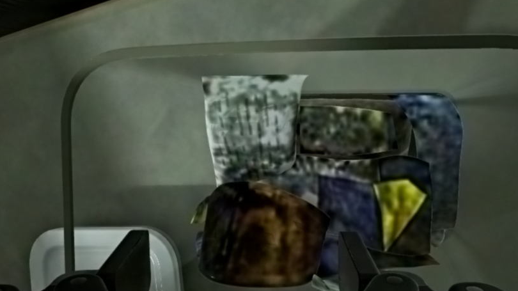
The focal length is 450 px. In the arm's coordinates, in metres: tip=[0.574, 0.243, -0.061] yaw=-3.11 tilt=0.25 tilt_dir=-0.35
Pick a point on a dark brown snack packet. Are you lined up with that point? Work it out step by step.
Dark brown snack packet: at (263, 233)
Going straight down, the gripper lands at: (266, 229)
Gap right in the picture: about -0.001 m
Gap up in the picture: about -0.002 m
Picture right, in the arm's axes = (cos(yaw), sin(yaw)) = (cos(-3.11), sin(-3.11)) = (-1.000, -0.032)
Picture up, in the arm's axes = (-sin(yaw), cos(yaw)) = (0.032, -1.000)
Move = gap right * picture right + gap up * picture up = -0.001 * (-1.000, -0.032) + (-0.002) * (0.032, -1.000) = (0.001, 0.002) m
Goal = tip + move = (0.574, 0.243) + (0.001, 0.002) = (0.575, 0.245) m
Length of the move = sqrt(0.001^2 + 0.002^2) = 0.002 m
Lined up (within 0.02 m)? 0.002 < 0.02, so yes
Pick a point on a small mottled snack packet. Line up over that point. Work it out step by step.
Small mottled snack packet: at (357, 128)
Going straight down, the gripper lands at: (266, 229)
Gap right in the picture: about 0.037 m
Gap up in the picture: about 0.045 m
Picture right, in the arm's axes = (cos(yaw), sin(yaw)) = (cos(-3.11), sin(-3.11)) = (-1.000, -0.032)
Picture up, in the arm's axes = (-sin(yaw), cos(yaw)) = (0.032, -1.000)
Move = gap right * picture right + gap up * picture up = 0.037 * (-1.000, -0.032) + 0.045 * (0.032, -1.000) = (-0.036, -0.046) m
Goal = tip + move = (0.574, 0.243) + (-0.036, -0.046) = (0.538, 0.197) m
Length of the move = sqrt((-0.036)^2 + (-0.046)^2) = 0.058 m
Lined up before the move (within 0.02 m)? 0.058 >= 0.02, so no
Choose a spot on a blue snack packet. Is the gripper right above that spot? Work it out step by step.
Blue snack packet: at (431, 121)
Going straight down, the gripper lands at: (266, 229)
Gap right in the picture: about 0.074 m
Gap up in the picture: about 0.048 m
Picture right, in the arm's axes = (cos(yaw), sin(yaw)) = (cos(-3.11), sin(-3.11)) = (-1.000, -0.032)
Picture up, in the arm's axes = (-sin(yaw), cos(yaw)) = (0.032, -1.000)
Move = gap right * picture right + gap up * picture up = 0.074 * (-1.000, -0.032) + 0.048 * (0.032, -1.000) = (-0.072, -0.050) m
Goal = tip + move = (0.574, 0.243) + (-0.072, -0.050) = (0.502, 0.193) m
Length of the move = sqrt((-0.072)^2 + (-0.050)^2) = 0.088 m
Lined up (within 0.02 m)? 0.088 >= 0.02, so no
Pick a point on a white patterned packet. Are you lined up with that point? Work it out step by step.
White patterned packet: at (259, 135)
Going straight down, the gripper lands at: (266, 229)
Gap right in the picture: about -0.007 m
Gap up in the picture: about 0.041 m
Picture right, in the arm's axes = (cos(yaw), sin(yaw)) = (cos(-3.11), sin(-3.11)) = (-1.000, -0.032)
Picture up, in the arm's axes = (-sin(yaw), cos(yaw)) = (0.032, -1.000)
Move = gap right * picture right + gap up * picture up = -0.007 * (-1.000, -0.032) + 0.041 * (0.032, -1.000) = (0.008, -0.041) m
Goal = tip + move = (0.574, 0.243) + (0.008, -0.041) = (0.582, 0.202) m
Length of the move = sqrt(0.008^2 + (-0.041)^2) = 0.042 m
Lined up (within 0.02 m)? 0.042 >= 0.02, so no
